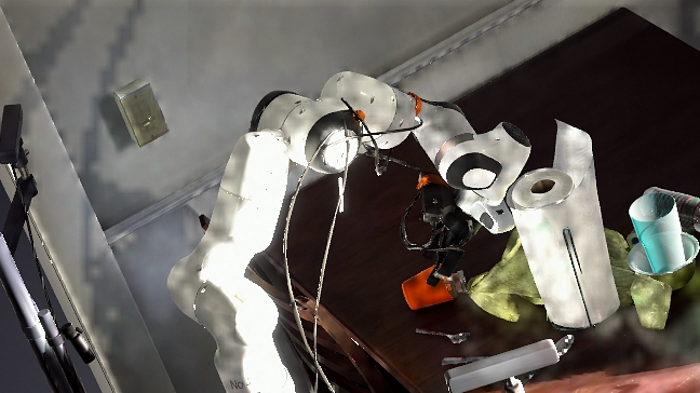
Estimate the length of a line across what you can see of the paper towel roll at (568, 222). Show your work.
Physical size ≈ 15.6 cm
Endpoints: (518, 232), (601, 217)
Apparent size = √((601 - 518)² + (232 - 217)²) = 84 px
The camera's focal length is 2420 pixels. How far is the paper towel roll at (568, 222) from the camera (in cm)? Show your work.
Depth = focal length × physical size / apparent size = 2420 × 15.6 / 84 = 449.4 cm
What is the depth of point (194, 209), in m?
5.03
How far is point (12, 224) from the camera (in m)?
4.40
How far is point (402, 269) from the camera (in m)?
4.80
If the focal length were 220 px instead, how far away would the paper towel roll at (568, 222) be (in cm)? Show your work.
Depth = focal length × physical size / apparent size = 220 × 15.6 / 84 = 40.9 cm
